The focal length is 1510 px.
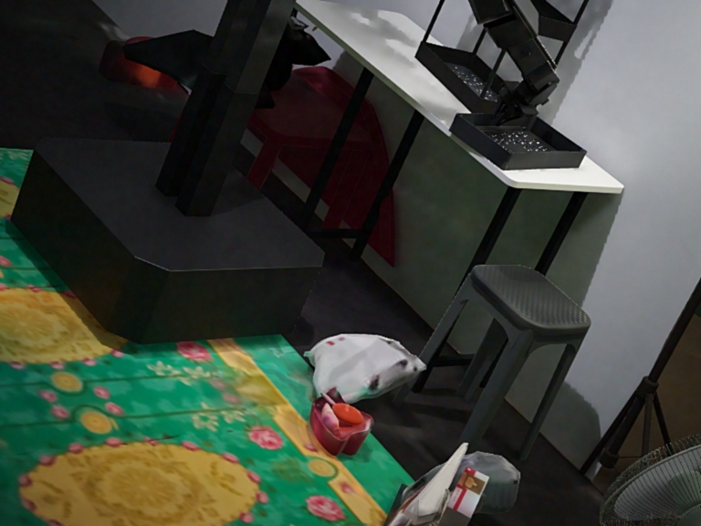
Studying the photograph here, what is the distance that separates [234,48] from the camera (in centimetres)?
365.4

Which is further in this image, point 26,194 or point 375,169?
point 375,169

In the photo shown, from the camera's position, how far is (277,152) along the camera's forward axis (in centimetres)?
426.0

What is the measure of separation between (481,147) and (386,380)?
0.614m

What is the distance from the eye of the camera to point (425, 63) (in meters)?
4.054

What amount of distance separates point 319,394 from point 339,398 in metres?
0.055

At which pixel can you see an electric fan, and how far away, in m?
(681,479), 2.754 m

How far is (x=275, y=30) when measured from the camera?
11.709 feet

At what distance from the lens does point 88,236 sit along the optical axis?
3.582 meters

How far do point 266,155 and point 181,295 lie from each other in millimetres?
822

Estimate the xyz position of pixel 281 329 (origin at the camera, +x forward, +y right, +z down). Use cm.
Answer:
(385.4, -17.5, 16.8)

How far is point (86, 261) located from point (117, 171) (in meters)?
0.321

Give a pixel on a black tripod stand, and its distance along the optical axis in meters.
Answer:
[638, 402], 3.760 meters

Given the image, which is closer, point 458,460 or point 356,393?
point 458,460

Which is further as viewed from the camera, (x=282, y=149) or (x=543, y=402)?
(x=282, y=149)

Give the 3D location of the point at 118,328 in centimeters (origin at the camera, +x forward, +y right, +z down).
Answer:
(353.7, -54.3, 15.2)

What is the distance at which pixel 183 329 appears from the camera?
11.861 feet

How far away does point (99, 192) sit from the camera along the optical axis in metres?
3.671

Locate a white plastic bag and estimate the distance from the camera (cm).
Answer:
[340, 370], 372.2 cm

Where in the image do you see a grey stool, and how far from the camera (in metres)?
(544, 313), 3.628 metres

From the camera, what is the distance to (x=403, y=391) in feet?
12.615

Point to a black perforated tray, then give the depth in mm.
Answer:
(464, 126), 3644 mm
